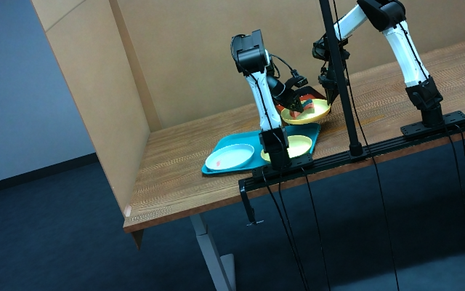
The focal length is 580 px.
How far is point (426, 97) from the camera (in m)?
1.794
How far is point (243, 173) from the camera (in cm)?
202.4
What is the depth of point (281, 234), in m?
2.942
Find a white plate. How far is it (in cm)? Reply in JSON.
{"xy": [232, 159], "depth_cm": 213.1}
